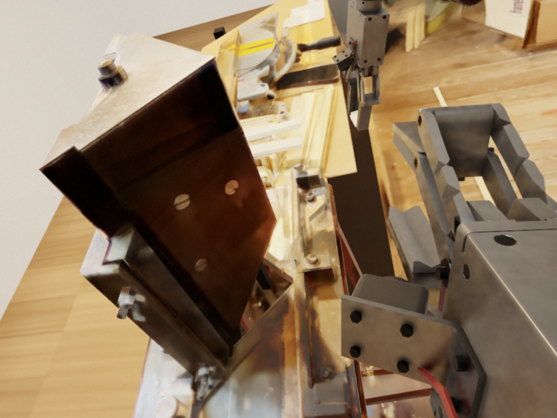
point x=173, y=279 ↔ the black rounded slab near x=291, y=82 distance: 81.1 cm
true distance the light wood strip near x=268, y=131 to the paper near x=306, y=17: 76.0 cm
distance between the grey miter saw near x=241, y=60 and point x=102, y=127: 87.6 cm
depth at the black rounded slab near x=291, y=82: 103.0 cm
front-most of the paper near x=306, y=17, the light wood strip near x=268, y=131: the light wood strip
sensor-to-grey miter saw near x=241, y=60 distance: 104.0 cm
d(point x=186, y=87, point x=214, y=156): 6.2 cm
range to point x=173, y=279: 33.6 cm
